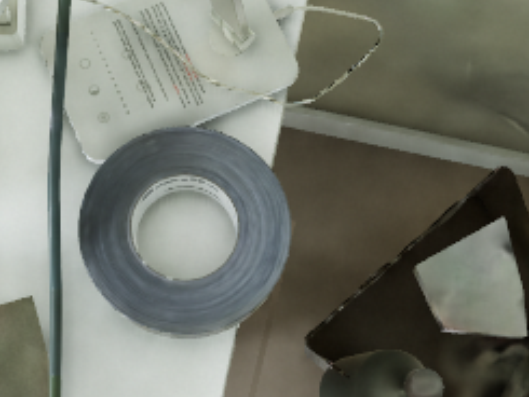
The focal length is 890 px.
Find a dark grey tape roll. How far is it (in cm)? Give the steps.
Position in the image: (182, 147)
Edge pixels: (77, 233), (291, 233)
Size in the image = 291 - 77 = 214 px
Actual size ≈ 15.5 cm
Depth = focal length * actual size / size in the image = 890 * 15.5 / 214 = 64.5 cm
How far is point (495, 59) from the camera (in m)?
1.116
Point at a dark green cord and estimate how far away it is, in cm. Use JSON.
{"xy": [55, 257], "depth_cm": 62.9}
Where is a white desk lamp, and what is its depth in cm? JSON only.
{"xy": [208, 16], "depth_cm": 72.6}
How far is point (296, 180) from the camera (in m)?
1.481
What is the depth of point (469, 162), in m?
1.490
